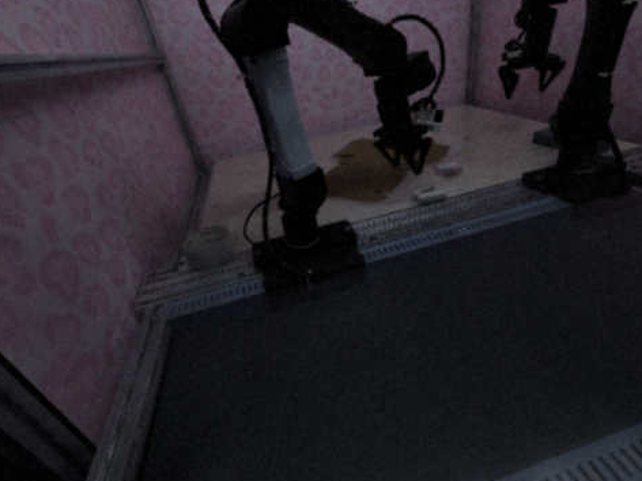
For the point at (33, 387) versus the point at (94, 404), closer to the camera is the point at (94, 404).
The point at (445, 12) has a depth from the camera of 114.5cm.
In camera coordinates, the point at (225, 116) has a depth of 117.4cm.
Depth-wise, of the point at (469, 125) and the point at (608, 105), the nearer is the point at (608, 105).
